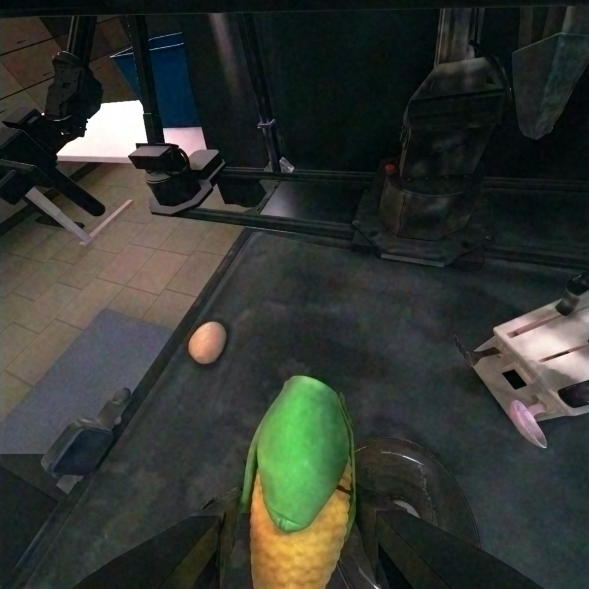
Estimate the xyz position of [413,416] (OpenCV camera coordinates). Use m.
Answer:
(0.131, 0.134, 0.257)

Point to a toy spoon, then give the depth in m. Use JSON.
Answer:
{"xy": [525, 416], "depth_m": 0.191}

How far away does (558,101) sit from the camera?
3.47 inches

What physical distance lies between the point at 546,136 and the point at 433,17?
250mm

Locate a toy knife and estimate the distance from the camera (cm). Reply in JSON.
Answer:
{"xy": [571, 399], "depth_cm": 12.5}

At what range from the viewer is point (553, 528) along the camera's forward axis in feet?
0.646

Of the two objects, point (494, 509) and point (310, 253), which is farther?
point (310, 253)

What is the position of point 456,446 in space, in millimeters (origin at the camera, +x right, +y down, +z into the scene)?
(165, 155, 237)

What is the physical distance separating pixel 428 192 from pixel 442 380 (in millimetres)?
234

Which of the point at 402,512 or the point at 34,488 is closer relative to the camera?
the point at 402,512

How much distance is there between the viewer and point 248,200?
2.381 feet

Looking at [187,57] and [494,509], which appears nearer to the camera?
[494,509]

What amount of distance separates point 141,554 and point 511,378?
13.52 inches

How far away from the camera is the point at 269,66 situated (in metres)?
0.425

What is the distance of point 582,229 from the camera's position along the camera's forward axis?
357mm

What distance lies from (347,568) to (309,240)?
40.5cm

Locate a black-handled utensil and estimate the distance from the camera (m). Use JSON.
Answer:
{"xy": [579, 289], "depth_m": 0.137}

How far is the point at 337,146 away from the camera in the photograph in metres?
0.490

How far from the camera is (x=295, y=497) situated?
81 millimetres

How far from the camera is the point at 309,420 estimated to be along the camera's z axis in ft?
0.325

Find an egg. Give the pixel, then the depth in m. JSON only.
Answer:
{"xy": [208, 337], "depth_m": 0.307}

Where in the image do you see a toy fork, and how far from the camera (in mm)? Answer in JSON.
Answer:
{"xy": [475, 356], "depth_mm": 219}
